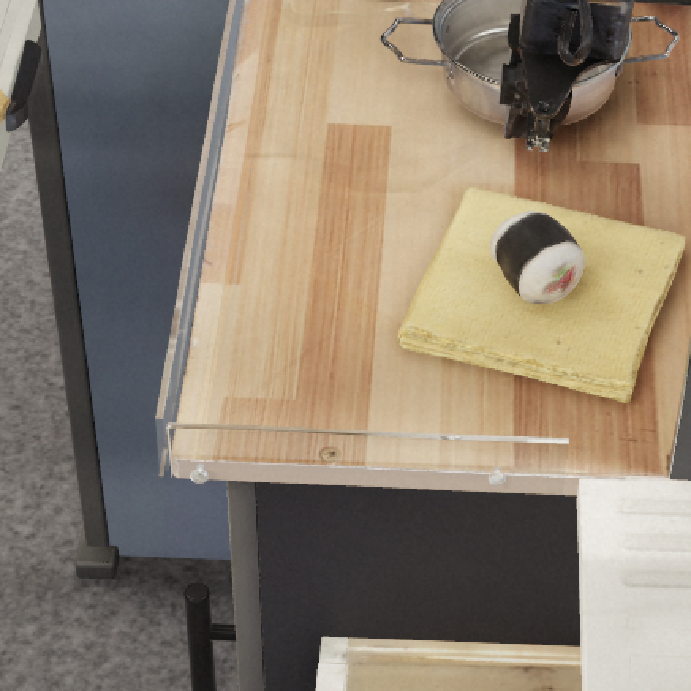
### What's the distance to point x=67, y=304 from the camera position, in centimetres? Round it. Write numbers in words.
one hundred thirty-six centimetres

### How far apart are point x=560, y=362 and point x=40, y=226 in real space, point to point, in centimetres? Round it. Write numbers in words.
one hundred five centimetres

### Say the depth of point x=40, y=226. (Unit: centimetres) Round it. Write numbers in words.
one hundred eighty-two centimetres

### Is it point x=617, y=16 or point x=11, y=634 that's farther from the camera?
point x=11, y=634

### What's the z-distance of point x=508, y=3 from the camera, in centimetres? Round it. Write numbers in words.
one hundred one centimetres

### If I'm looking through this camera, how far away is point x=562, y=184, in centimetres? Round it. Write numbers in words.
ninety-four centimetres

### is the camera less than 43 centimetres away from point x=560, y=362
no

